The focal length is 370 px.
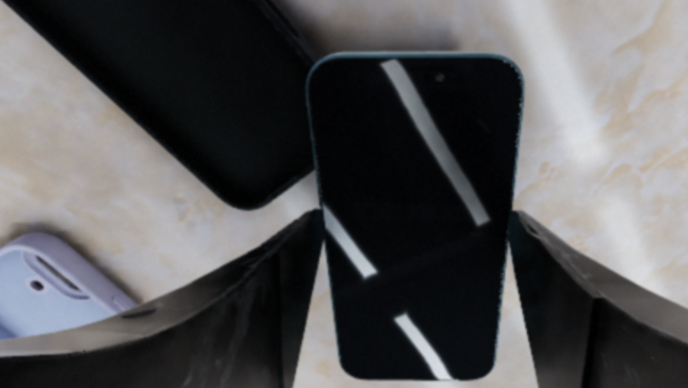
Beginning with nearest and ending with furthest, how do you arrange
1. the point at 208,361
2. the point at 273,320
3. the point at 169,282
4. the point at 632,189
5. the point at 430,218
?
the point at 208,361
the point at 273,320
the point at 430,218
the point at 632,189
the point at 169,282

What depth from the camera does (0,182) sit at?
213 mm

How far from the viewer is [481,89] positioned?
111mm

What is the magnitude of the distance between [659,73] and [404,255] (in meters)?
0.134

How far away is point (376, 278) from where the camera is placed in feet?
0.505

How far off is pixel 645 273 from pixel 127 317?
22.7cm

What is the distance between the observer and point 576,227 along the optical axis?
0.174 metres

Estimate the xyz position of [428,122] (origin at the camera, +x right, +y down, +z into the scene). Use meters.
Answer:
(0.029, -0.024, 0.119)

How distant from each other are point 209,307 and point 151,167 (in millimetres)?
135

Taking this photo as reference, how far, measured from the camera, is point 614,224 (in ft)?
0.555

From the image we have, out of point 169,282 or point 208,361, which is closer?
point 208,361

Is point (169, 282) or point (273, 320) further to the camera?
point (169, 282)

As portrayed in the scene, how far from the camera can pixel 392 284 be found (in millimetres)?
154

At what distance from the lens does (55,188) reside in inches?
8.26

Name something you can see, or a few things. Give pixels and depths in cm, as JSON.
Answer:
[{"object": "black phone case", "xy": [157, 32], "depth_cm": 16.1}]

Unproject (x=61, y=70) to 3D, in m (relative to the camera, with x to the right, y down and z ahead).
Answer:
(-0.113, -0.053, 0.180)

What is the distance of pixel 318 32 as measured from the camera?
0.153 m
